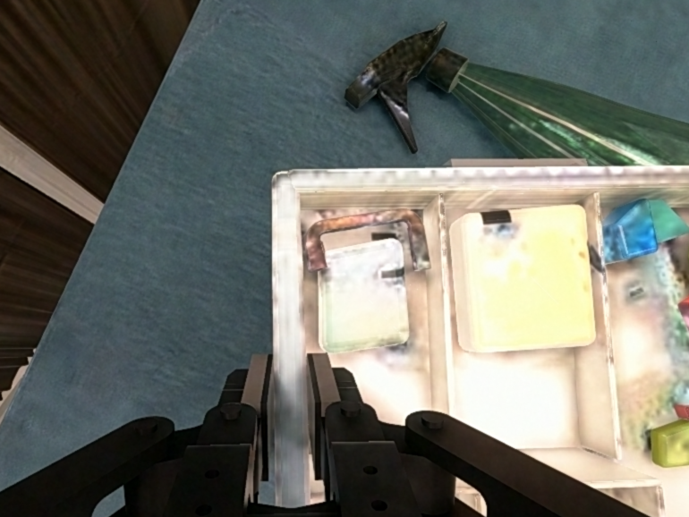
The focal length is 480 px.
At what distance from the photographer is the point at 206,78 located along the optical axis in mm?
415

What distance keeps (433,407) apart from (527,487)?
10.1cm

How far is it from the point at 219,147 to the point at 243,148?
2.1 cm

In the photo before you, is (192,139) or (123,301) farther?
(192,139)

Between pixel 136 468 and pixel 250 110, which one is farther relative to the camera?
pixel 250 110

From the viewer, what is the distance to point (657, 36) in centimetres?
46.8

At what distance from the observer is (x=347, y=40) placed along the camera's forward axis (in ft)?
1.428

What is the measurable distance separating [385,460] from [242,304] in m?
0.313

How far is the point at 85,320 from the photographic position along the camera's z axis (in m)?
0.369

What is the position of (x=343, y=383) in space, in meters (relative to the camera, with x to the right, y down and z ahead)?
(-0.001, 0.037, 0.140)

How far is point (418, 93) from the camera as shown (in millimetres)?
434

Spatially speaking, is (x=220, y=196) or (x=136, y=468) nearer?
(x=136, y=468)

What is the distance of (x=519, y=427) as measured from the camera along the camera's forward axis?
19.2cm

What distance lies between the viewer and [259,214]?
399 millimetres

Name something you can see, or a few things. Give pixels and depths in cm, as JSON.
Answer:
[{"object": "pale yellow square block", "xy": [542, 270], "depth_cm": 18.2}, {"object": "small yellow-green block", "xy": [684, 439], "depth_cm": 19.2}]

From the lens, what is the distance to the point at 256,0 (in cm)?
43.3

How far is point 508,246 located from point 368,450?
0.381 feet

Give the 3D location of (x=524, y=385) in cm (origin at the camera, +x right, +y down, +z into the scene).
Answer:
(7.1, 5.0, 19.5)
